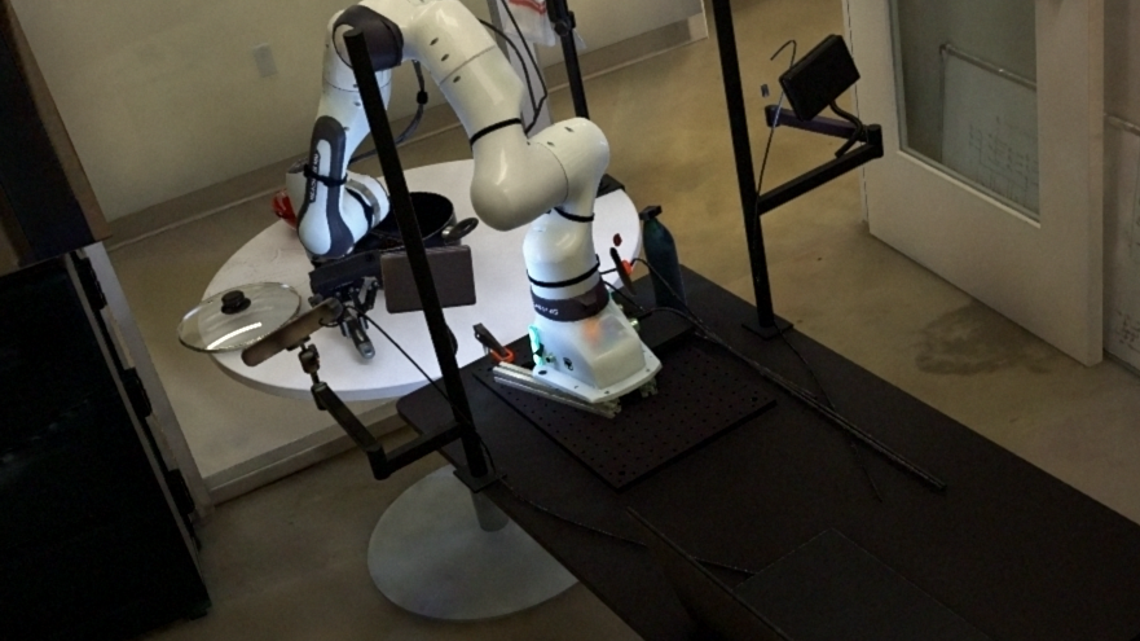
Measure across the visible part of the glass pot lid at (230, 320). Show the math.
True span ~ 24.7 cm
Edge pixels: (182, 345), (295, 288)
Apparent span = sqrt((295 - 182)**2 + (345 - 288)**2) = 127 px
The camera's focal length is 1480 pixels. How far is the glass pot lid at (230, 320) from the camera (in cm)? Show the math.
Distance from the camera = focal length * true span / apparent span = 1480 * 24.7 / 127 = 287.8 cm
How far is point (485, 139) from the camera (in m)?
2.208
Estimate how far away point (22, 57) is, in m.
2.660
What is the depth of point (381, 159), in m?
1.979
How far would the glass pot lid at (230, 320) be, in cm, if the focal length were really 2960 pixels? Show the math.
Distance from the camera = focal length * true span / apparent span = 2960 * 24.7 / 127 = 575.7 cm
